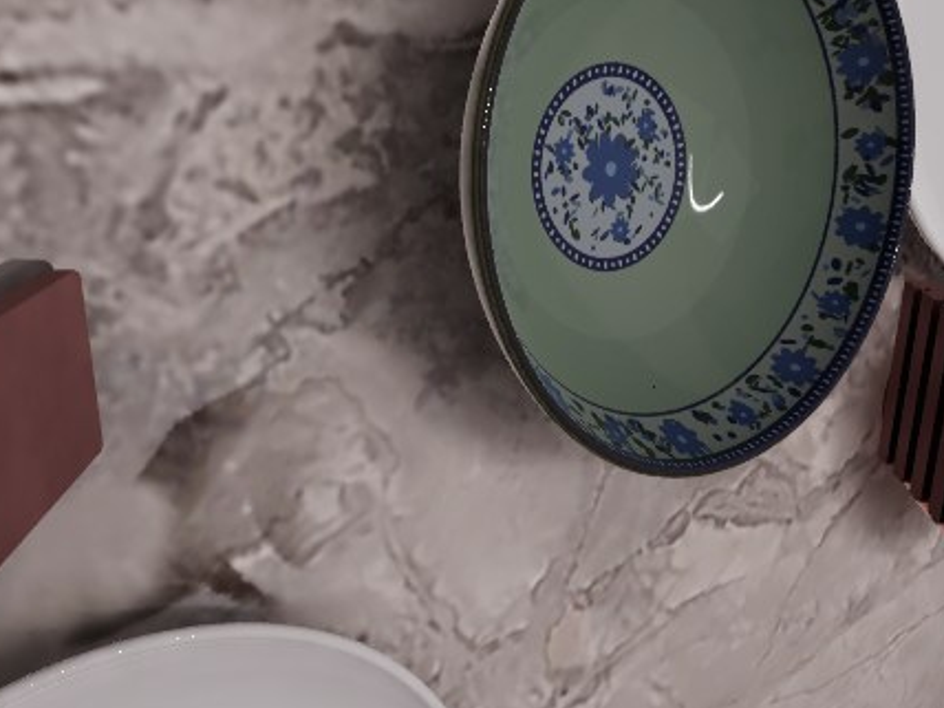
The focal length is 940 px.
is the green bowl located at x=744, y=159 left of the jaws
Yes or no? no
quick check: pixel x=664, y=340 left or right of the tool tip My answer: right.
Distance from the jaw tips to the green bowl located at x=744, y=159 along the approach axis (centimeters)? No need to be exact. That'd be 18 cm.
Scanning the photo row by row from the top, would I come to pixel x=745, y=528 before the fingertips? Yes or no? No.
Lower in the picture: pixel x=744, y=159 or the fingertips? In the picture, the fingertips appear lower than pixel x=744, y=159.
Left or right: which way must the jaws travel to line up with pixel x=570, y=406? Hmm, right.
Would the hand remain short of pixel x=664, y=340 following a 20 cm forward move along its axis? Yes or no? no
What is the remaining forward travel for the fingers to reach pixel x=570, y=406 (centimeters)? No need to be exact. 10 cm along the approach axis.
